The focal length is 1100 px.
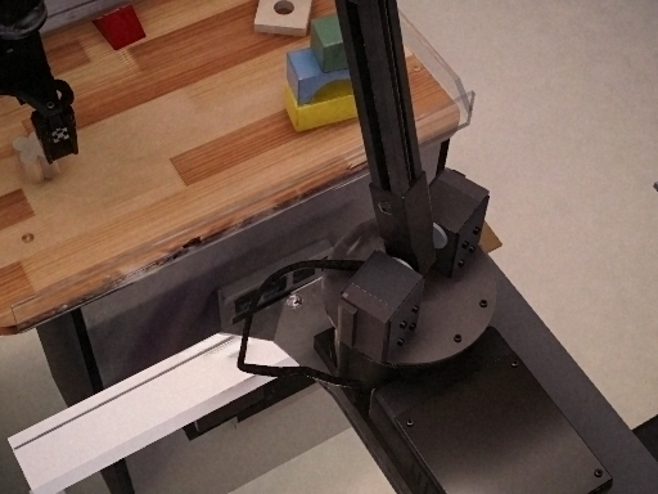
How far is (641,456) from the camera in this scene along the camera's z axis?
68.4 centimetres

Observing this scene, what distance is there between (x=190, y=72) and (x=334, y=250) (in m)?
0.296

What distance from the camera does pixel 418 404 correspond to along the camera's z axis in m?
0.635

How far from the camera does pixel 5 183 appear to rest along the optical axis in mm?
818

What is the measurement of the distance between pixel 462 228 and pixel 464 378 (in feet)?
0.316

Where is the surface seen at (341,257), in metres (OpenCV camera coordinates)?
(0.007, 0.006, 0.649)

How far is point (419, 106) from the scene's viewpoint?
34.31 inches

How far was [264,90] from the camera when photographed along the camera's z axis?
2.873 ft

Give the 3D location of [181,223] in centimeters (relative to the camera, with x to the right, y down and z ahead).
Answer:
(-10.8, -1.7, 80.3)

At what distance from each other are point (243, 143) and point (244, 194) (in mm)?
49

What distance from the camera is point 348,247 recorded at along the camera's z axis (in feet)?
2.141

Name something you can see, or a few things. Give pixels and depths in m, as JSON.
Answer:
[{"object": "red block", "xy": [120, 25], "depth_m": 0.894}, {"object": "arch block", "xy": [303, 62], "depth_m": 0.813}]

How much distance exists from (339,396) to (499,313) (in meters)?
0.125

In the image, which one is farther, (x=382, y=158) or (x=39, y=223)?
(x=39, y=223)

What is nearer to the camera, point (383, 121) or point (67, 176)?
point (383, 121)

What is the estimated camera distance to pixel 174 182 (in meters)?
0.823

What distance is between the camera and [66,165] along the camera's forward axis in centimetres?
82.9
